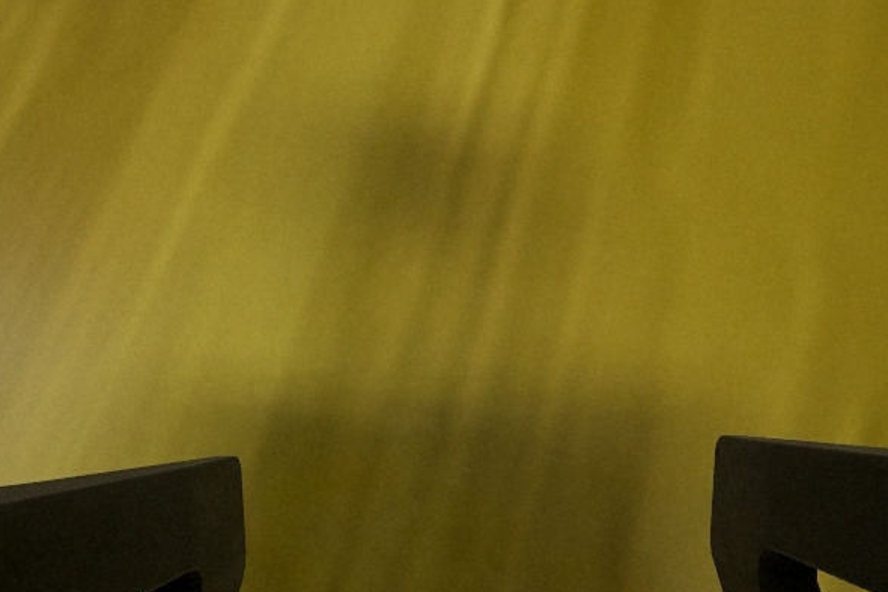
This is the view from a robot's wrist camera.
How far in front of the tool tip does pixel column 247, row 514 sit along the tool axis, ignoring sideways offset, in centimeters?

6.8 cm

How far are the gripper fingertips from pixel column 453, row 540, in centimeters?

7.9 cm

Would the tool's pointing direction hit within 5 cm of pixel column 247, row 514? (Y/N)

N

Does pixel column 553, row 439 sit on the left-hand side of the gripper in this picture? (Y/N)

N

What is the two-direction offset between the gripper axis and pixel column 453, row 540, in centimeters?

left 0.4 cm and down 4.3 cm

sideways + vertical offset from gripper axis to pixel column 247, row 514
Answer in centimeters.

left 4.7 cm and down 3.9 cm

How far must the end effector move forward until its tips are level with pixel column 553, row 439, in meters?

0.076 m

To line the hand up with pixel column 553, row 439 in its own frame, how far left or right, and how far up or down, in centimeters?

right 1.7 cm and down 2.6 cm

